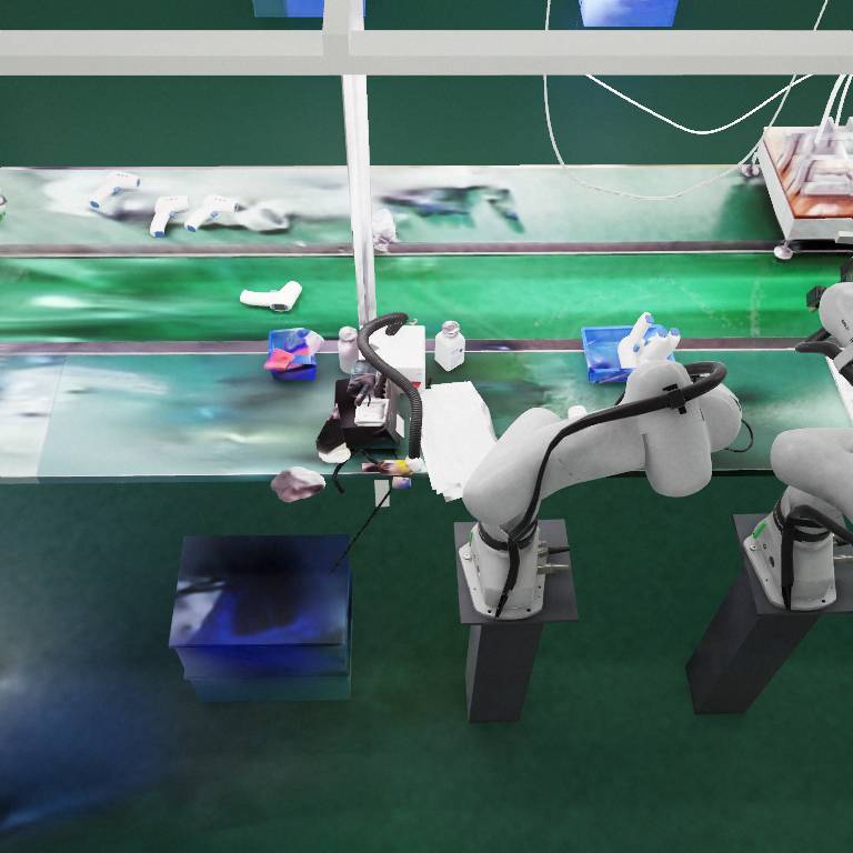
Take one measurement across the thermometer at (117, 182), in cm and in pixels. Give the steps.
Real span: about 13.6 cm
Opposite edges: (90, 196), (134, 175)
Span in the image = sqrt((134 - 90)^2 + (196 - 175)^2) = 49 px
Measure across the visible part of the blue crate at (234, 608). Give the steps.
Real span: about 47.0 cm
Opposite edges: (172, 619), (353, 617)
Span in the image = sqrt((353 - 172)^2 + (619 - 617)^2) = 181 px
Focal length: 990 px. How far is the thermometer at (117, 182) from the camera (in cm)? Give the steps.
Distance = focal length * real span / span in the image = 990 * 13.6 / 49 = 274.8 cm
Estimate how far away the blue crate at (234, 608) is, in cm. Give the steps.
Distance = focal length * real span / span in the image = 990 * 47.0 / 181 = 257.1 cm
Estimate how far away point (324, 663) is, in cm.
246.6
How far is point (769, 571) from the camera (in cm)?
207.9
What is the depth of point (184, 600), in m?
2.42
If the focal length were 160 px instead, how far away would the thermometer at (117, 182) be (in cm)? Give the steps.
Distance = focal length * real span / span in the image = 160 * 13.6 / 49 = 44.4 cm
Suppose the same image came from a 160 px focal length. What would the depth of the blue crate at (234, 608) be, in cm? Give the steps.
Distance = focal length * real span / span in the image = 160 * 47.0 / 181 = 41.5 cm
